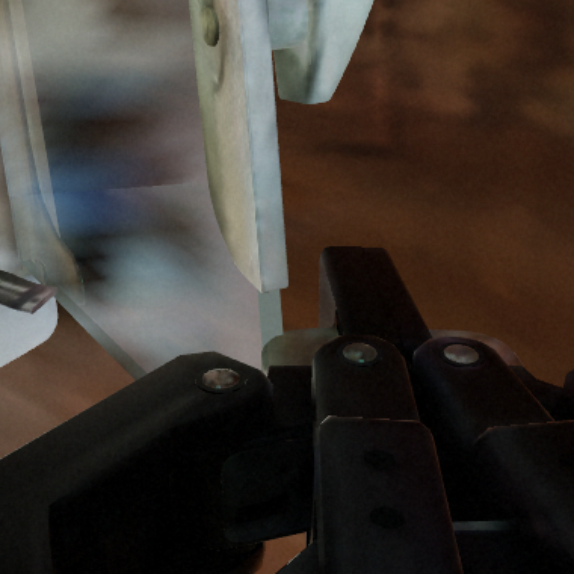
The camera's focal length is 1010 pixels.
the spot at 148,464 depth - 4.2 in
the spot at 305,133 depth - 10.2 in
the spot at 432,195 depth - 9.5 in
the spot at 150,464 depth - 4.2 in
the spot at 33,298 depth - 10.2 in
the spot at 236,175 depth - 5.4 in
